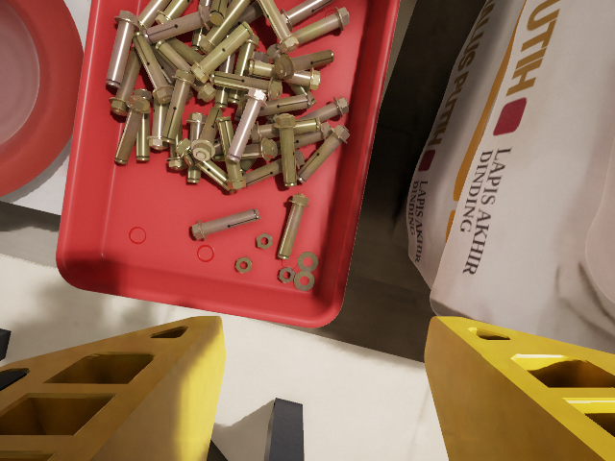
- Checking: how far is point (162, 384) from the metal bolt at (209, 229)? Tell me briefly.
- They're about 0.28 m apart.
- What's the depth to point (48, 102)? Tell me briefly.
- Roughly 0.31 m.
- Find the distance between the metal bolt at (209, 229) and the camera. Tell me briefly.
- Its depth is about 0.33 m.
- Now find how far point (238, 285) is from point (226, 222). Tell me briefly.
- Roughly 0.06 m.
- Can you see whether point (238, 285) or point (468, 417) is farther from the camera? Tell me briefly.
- Point (238, 285) is farther.
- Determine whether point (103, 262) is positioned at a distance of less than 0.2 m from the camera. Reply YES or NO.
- NO
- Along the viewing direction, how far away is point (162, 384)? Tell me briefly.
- I'd say 0.05 m.
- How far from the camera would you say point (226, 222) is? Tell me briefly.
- Estimated at 0.33 m.
